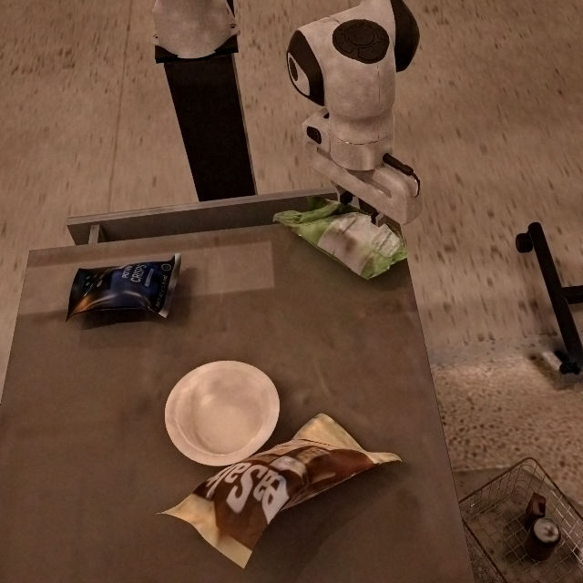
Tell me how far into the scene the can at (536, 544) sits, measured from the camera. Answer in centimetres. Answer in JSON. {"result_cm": 164.8}
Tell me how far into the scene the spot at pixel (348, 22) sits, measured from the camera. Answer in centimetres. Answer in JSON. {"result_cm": 90.7}
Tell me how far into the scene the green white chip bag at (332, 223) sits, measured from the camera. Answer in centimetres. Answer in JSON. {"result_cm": 113.7}
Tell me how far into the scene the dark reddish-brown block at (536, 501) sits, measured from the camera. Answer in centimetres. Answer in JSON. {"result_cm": 169.5}
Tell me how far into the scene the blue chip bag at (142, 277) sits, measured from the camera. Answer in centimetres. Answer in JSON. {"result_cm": 109.7}
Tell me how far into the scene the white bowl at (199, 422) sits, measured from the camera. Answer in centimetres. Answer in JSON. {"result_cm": 101.7}
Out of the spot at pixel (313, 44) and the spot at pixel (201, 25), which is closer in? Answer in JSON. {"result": "spot at pixel (313, 44)"}
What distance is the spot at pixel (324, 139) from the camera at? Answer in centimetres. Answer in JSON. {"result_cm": 101.3}
